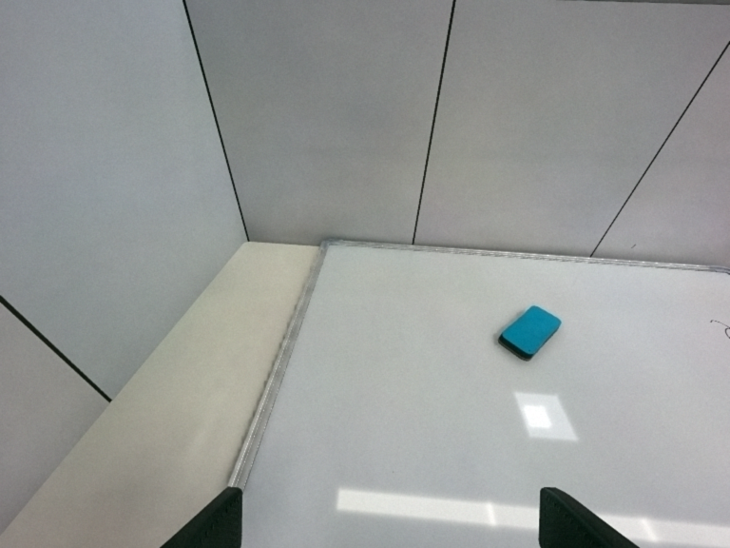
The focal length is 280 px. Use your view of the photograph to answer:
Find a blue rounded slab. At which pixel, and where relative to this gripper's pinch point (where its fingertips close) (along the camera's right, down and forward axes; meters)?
(527,331), offset (0.241, 0.007, 0.333)

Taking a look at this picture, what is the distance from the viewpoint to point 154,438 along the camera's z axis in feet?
1.058

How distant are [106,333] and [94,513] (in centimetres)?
18.1

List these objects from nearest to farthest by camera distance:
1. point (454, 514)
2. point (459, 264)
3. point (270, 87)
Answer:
1. point (454, 514)
2. point (270, 87)
3. point (459, 264)

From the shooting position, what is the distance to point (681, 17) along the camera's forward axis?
391 millimetres

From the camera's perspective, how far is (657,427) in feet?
1.112

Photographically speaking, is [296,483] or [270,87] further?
[270,87]

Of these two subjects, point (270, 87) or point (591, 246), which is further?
point (591, 246)

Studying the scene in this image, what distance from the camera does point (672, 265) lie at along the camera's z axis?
608 millimetres

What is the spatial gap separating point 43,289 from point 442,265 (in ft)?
1.876

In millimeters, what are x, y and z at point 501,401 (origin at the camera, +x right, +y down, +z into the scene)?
(175, 164, 359)

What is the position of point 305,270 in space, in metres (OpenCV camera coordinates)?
(-0.123, -0.007, 0.576)

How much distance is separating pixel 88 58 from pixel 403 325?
19.61 inches

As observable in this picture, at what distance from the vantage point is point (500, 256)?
61.9 cm

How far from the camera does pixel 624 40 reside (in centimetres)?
40.9

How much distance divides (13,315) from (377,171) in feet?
1.681

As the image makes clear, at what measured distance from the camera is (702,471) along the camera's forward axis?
30.4cm

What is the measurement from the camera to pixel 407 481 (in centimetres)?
28.9
